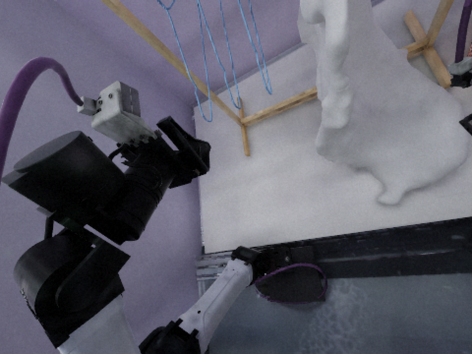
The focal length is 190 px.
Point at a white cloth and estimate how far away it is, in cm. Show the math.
Position in the image: (353, 69)
Edges: (297, 23), (435, 181)
Apparent size = sqrt((435 - 297)**2 + (181 - 23)**2) = 210 px
Real size ~ 51.5 cm
Depth = focal length * real size / apparent size = 190 * 51.5 / 210 = 46.6 cm
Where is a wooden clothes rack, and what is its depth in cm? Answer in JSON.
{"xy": [442, 78], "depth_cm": 50.2}
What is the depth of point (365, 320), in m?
0.479
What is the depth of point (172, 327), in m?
0.337
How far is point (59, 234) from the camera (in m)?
0.205
